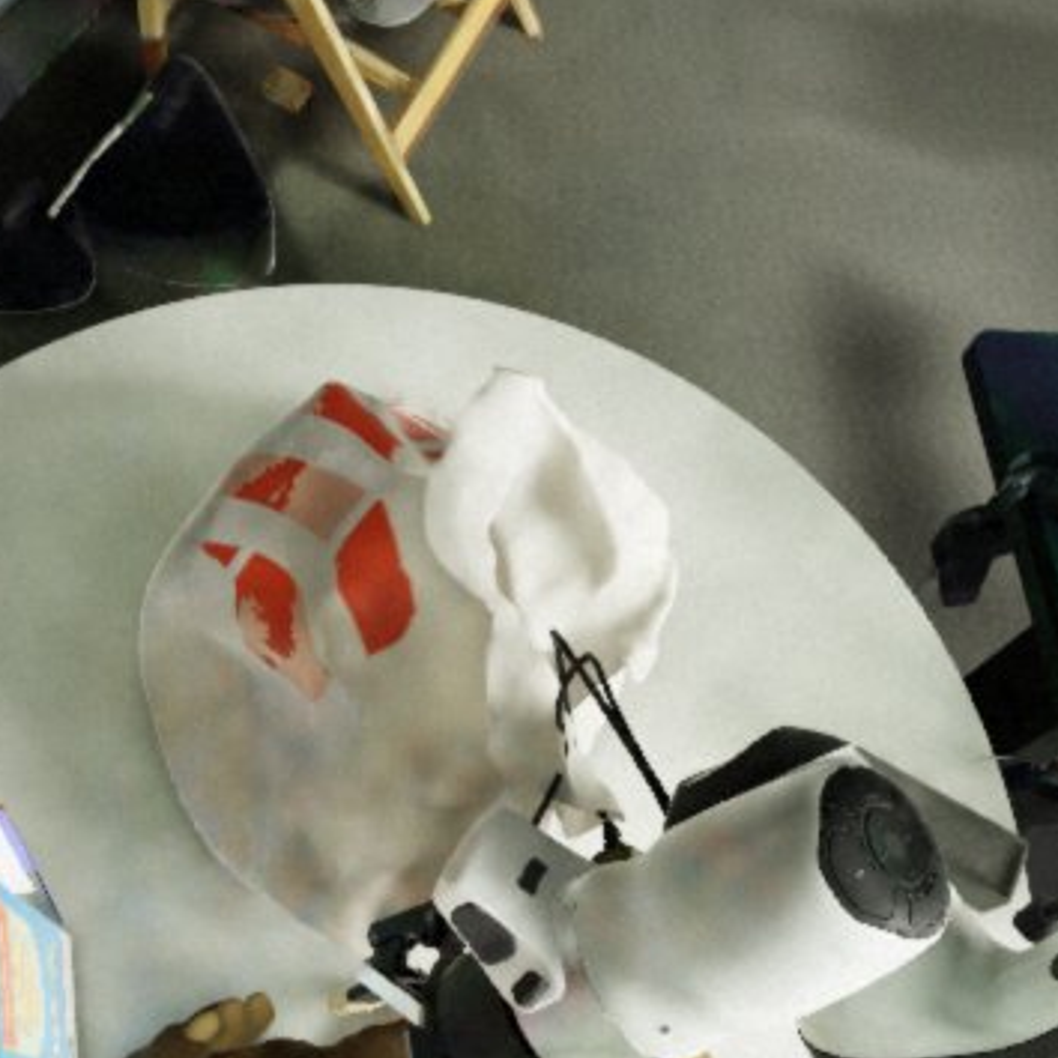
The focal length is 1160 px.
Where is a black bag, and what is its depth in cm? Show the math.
Location: (198, 189)
Edge pixels: (110, 130), (274, 262)
Apparent size = √((274 − 110)² + (262 − 130)²) = 211 px
True size ≈ 38.8 cm
Distance from the camera = focal length × true size ÷ apparent size = 1160 × 38.8 ÷ 211 = 213.3 cm
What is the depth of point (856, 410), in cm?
229.0
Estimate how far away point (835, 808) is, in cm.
43.8
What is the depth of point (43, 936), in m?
0.639
